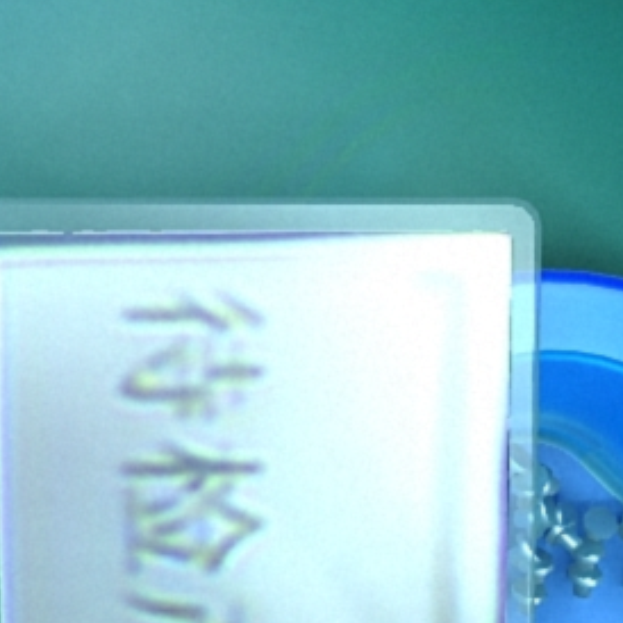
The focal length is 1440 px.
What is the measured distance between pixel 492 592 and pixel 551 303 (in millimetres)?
74

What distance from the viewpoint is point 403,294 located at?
6.08 inches

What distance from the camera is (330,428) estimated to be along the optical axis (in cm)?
15.6

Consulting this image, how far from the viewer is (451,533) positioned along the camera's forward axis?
15.8cm

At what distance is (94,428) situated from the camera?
15.5 cm

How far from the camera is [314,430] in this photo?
0.156 m

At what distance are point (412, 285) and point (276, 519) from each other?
0.030m

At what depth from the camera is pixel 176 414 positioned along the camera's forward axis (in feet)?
0.510

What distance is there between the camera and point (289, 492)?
15.7 cm

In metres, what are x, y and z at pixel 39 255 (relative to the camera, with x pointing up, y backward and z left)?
(0.006, -0.153, 0.029)

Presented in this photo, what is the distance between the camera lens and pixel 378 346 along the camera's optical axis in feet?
0.509

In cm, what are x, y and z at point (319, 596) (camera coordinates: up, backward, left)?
(-3.1, -15.8, -0.1)

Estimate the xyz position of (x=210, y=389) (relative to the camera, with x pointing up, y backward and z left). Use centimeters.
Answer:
(-0.8, -15.5, 1.1)

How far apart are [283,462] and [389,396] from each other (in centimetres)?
1.4

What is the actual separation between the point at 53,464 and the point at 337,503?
0.102 ft

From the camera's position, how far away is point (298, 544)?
157 mm

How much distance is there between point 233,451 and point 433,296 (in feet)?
0.090

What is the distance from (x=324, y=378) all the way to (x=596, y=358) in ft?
0.265
